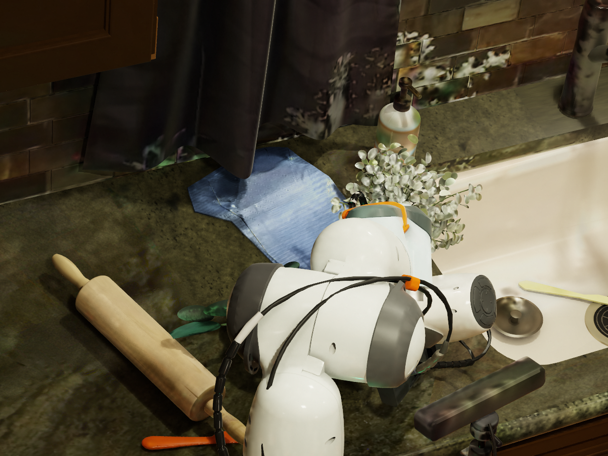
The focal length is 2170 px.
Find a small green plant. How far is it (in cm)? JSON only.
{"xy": [185, 313], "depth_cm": 291.3}
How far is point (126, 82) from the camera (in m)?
3.066
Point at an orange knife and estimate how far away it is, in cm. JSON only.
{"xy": [157, 443], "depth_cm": 288.0}
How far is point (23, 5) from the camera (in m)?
2.514
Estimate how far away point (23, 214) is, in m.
3.173
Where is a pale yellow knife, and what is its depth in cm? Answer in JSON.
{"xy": [555, 290], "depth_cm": 346.4}
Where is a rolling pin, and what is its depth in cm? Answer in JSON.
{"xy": [161, 365], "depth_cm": 291.5}
